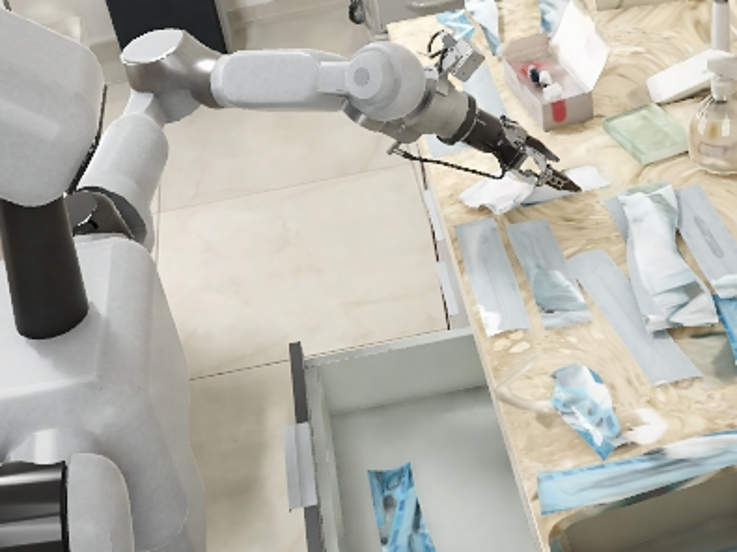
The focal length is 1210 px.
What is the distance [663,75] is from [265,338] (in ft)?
4.81

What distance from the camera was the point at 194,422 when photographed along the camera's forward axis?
2789 mm

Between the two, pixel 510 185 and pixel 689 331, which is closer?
pixel 689 331

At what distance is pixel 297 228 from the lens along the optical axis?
3332 millimetres

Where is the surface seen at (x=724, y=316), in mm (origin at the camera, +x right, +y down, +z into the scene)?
(393, 43, 1363)

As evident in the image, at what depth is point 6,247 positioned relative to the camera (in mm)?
1099

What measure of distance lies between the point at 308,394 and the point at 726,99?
692 millimetres

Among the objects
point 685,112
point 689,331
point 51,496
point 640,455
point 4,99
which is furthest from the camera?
point 685,112

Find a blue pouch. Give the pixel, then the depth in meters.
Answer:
(413, 545), 1.618 meters

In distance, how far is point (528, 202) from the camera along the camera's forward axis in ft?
5.22

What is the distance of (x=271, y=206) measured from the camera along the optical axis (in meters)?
3.44

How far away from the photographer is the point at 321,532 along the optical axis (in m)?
1.52

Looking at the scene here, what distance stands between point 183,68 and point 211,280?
1.67 m

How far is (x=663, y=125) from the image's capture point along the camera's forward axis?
1655 millimetres

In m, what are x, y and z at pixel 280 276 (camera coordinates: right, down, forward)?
(-0.230, 0.002, 3.170)

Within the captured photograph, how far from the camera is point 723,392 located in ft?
4.19

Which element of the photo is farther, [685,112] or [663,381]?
[685,112]

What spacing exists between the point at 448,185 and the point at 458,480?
0.41m

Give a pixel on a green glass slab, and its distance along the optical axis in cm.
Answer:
(644, 122), 167.0 cm
